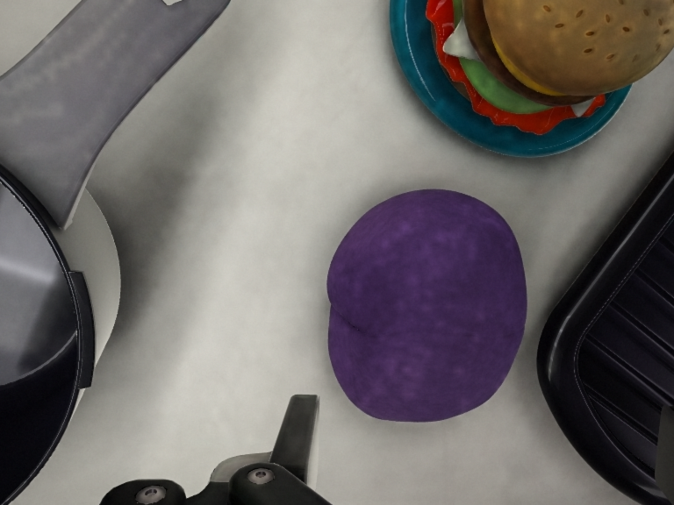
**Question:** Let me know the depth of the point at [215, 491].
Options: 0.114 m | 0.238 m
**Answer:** 0.114 m

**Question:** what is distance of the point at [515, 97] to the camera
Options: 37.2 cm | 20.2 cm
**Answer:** 20.2 cm

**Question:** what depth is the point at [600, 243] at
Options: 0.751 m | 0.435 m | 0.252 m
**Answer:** 0.252 m

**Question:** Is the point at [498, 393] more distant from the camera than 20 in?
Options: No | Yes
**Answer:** No

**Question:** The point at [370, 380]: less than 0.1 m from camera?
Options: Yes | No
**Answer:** No

